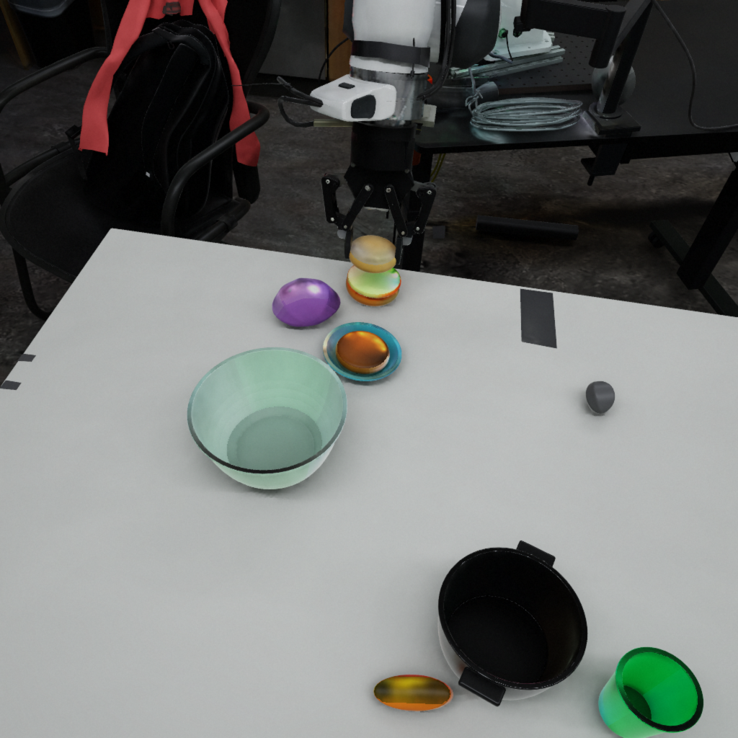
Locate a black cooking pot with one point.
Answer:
(532, 638)

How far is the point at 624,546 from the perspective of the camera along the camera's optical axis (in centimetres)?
64.6

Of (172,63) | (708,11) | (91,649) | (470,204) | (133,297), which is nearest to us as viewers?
(91,649)

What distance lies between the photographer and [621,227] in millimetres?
2316

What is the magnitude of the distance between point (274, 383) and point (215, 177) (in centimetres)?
105.1

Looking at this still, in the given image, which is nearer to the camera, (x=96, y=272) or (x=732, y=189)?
(x=96, y=272)

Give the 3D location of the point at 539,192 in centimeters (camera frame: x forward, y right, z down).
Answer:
(243.7, 66.7, -69.0)

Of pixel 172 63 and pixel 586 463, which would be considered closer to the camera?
pixel 586 463

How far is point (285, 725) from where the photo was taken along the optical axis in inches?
20.76

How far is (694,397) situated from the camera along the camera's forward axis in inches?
30.70

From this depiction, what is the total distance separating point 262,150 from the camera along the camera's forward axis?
2.543m

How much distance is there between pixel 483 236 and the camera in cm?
224.2

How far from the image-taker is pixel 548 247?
7.280 ft

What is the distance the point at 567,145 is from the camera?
1.143m

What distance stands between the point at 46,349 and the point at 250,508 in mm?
353

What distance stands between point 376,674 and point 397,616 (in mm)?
55

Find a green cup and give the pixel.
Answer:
[656, 690]

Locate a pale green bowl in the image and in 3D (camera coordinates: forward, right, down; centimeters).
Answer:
[251, 408], at (72.2, -13.6, 4.6)

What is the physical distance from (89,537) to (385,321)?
440mm

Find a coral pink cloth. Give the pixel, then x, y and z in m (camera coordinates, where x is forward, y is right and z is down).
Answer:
(101, 91), at (1.415, -0.609, -0.632)

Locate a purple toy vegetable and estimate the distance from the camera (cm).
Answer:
(298,293), 77.8 cm

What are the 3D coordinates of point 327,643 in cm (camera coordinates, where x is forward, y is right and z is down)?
(57.1, -3.8, 25.2)
